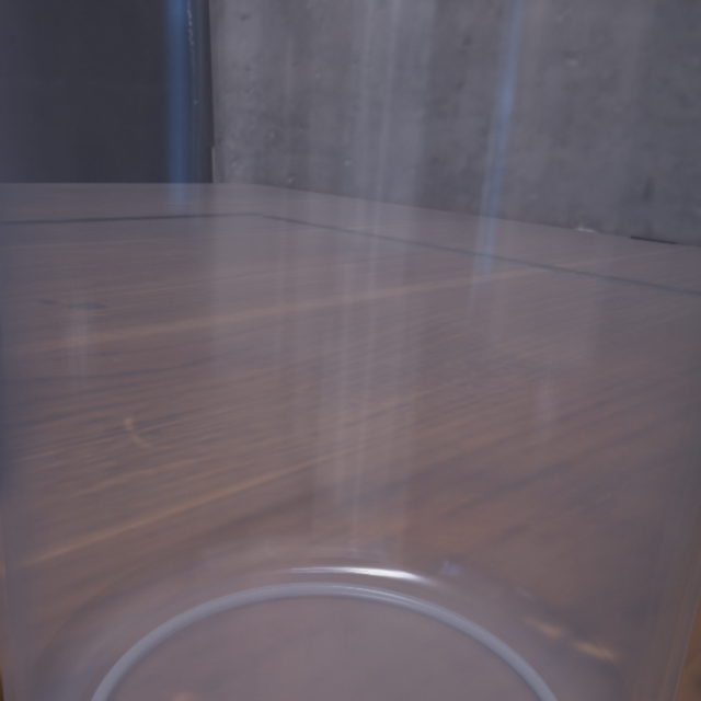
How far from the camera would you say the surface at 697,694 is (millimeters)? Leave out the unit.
101
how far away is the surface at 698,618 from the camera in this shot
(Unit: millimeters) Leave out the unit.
118
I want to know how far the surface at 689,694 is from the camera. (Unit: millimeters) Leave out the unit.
101
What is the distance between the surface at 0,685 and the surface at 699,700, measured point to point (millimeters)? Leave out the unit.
87
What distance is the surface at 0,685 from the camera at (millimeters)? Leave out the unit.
94
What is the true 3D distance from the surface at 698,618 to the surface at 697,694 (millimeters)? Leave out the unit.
19
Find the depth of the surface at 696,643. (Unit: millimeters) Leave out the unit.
112
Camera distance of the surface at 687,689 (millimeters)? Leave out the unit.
102
